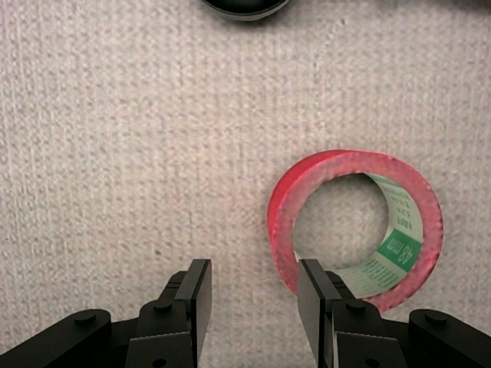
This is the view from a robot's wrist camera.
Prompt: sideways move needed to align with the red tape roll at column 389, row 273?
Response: right: 9 centimeters

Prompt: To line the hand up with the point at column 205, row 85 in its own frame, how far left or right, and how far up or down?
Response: left: 3 centimeters and up: 9 centimeters

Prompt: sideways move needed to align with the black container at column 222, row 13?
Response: left: 2 centimeters

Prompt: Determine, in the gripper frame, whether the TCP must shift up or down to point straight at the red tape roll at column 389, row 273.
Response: down

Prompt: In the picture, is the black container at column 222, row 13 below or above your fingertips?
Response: above

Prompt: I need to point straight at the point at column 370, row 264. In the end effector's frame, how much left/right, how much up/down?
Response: right: 8 centimeters and down: 3 centimeters

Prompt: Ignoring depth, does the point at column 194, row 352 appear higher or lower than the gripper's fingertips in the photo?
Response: lower

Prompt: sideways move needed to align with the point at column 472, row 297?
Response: right: 16 centimeters

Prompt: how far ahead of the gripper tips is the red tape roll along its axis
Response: roughly 8 centimeters

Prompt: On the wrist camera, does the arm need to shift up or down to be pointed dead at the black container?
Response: up

